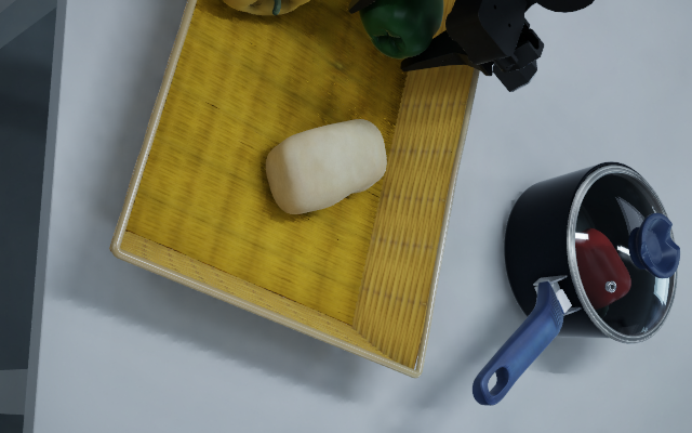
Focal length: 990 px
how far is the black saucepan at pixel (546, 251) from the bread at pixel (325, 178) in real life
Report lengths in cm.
25.0 cm
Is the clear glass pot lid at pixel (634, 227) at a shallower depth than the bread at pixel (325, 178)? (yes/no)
No
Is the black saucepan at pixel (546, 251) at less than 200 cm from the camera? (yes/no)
Yes
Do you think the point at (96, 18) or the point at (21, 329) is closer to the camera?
The point at (96, 18)
